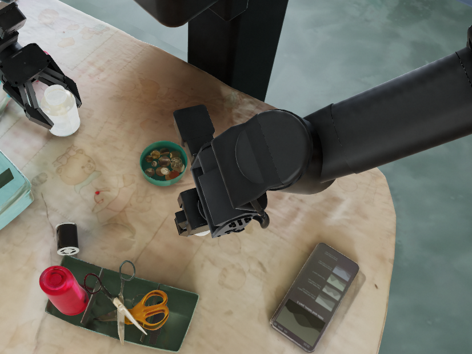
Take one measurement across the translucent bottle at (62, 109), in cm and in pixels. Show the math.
Actual size: about 5.5 cm
Edges: (45, 114), (76, 106)
Size in the image = sqrt((76 - 45)^2 + (114 - 106)^2) = 32 px
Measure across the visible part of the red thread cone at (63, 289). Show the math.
Actual size: about 4.7 cm
Edges: (50, 300), (76, 280)
Size in the image = sqrt((76 - 50)^2 + (300 - 280)^2) = 33 px
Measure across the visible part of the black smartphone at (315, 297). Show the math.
Actual size: about 7.8 cm
Edges: (292, 283), (337, 311)
Size in the image = sqrt((337 - 292)^2 + (311 - 283)^2) = 53 px
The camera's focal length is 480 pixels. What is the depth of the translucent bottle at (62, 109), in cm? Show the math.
Distance from the camera = focal length * actual size / size in the image = 480 * 5.5 / 32 = 82.5 cm
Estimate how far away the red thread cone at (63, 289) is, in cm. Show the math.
Distance from the camera = focal length * actual size / size in the image = 480 * 4.7 / 33 = 68.4 cm
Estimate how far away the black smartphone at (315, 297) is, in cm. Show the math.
Distance from the camera = focal length * actual size / size in the image = 480 * 7.8 / 53 = 70.6 cm
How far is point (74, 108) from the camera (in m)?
0.848
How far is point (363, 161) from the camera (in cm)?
46.1
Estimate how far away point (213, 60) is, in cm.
110.3
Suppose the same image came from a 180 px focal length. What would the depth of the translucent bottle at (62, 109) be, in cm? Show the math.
Distance from the camera = focal length * actual size / size in the image = 180 * 5.5 / 32 = 30.9 cm
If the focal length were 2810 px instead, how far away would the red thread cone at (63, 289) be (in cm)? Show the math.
Distance from the camera = focal length * actual size / size in the image = 2810 * 4.7 / 33 = 400.2 cm
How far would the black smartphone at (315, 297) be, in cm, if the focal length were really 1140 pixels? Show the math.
Distance from the camera = focal length * actual size / size in the image = 1140 * 7.8 / 53 = 167.8 cm
